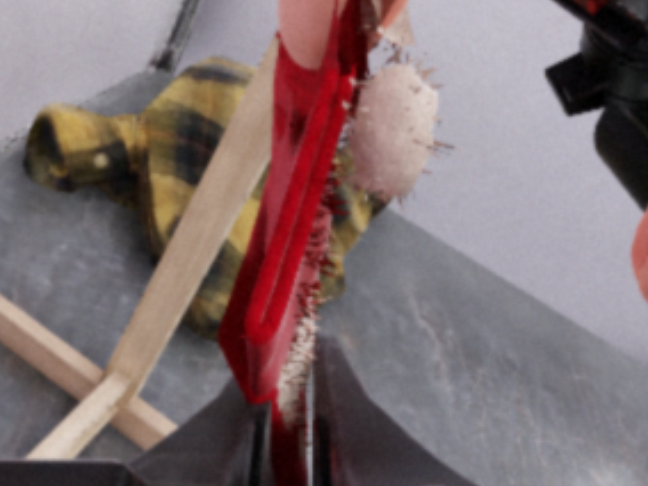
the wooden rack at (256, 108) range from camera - 33 cm
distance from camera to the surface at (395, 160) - 9 cm
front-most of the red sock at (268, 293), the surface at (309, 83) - The red sock at (268, 293)
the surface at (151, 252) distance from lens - 59 cm
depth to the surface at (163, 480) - 8 cm
